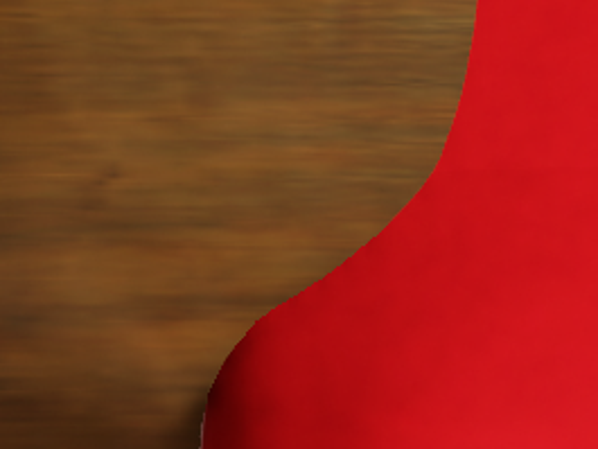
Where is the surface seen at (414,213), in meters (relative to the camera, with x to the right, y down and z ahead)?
(0.015, -0.001, 0.118)

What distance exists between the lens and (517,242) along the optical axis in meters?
0.114

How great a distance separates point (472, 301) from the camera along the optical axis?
0.111 metres

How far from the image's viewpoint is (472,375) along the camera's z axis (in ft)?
0.352

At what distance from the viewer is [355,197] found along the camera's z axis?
119 millimetres

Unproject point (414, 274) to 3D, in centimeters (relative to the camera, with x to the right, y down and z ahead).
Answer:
(1.4, 0.6, 11.4)

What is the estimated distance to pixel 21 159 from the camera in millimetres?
118

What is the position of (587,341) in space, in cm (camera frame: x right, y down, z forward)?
(3.4, 1.4, 10.9)

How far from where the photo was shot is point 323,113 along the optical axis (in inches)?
4.76

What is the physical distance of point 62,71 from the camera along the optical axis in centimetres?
12.0

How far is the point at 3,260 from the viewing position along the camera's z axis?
115 millimetres

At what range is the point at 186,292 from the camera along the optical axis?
0.116 meters
